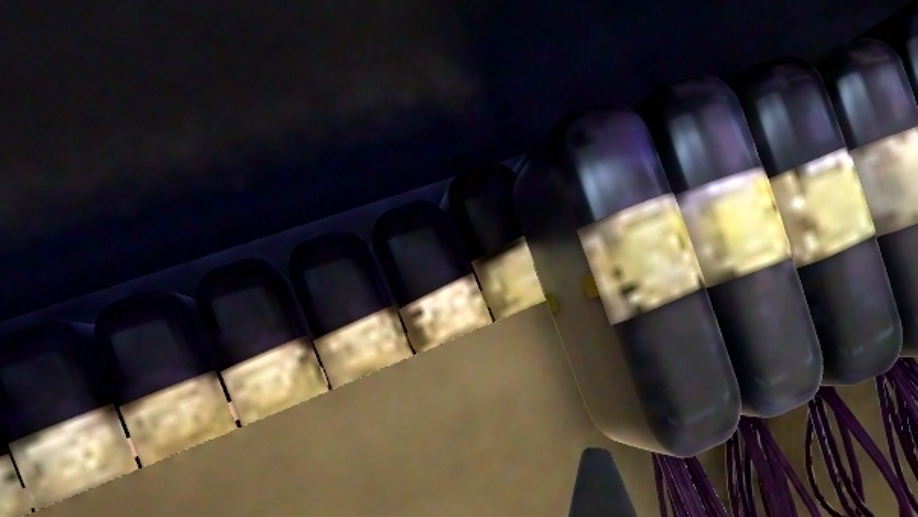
How far is the point at (x=791, y=160) beyond where the jaws currently end, along the gripper axis? 7.5 centimeters
In this picture, the point at (x=791, y=160) is left of the gripper or right? right
How far are you from the point at (x=87, y=306)? Measure from the fingertips. 18.5 centimeters
How big is the sideways gap from the hand to the point at (x=637, y=35), and which way? right: 1.2 centimeters
